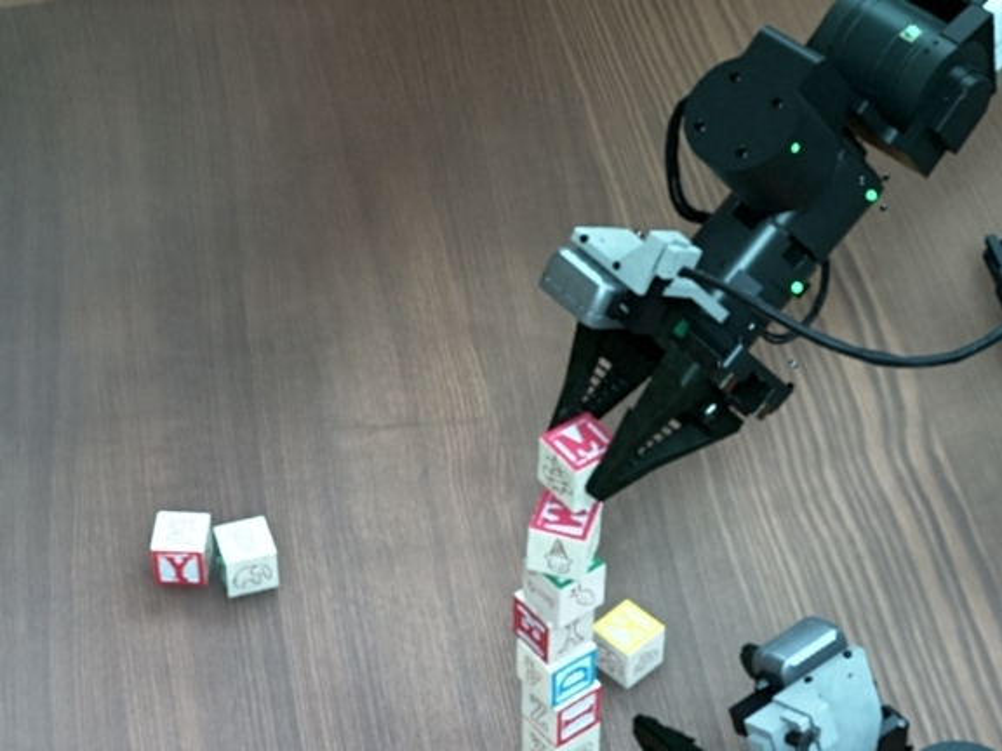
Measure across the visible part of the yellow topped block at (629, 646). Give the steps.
True size ≈ 4.1 cm
Opposite edges: (605, 615), (648, 670)
Size in the image = √((648 − 605)² + (670 − 615)²) = 70 px
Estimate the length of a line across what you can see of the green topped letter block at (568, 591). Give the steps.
True size ≈ 4.2 cm
Opposite edges: (521, 591), (603, 591)
Size in the image = 603 − 521 = 82 px
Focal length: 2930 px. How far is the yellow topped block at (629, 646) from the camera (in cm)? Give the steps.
Depth = focal length × true size / size in the image = 2930 × 4.1 / 70 = 171.6 cm
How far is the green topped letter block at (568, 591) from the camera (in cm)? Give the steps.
Depth = focal length × true size / size in the image = 2930 × 4.2 / 82 = 150.1 cm
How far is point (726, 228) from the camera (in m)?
1.41
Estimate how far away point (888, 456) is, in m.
1.81
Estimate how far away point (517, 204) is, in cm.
196.8
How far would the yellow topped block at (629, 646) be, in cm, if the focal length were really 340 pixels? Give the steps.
Depth = focal length × true size / size in the image = 340 × 4.1 / 70 = 19.9 cm
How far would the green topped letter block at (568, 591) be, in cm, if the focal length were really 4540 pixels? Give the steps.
Depth = focal length × true size / size in the image = 4540 × 4.2 / 82 = 232.5 cm
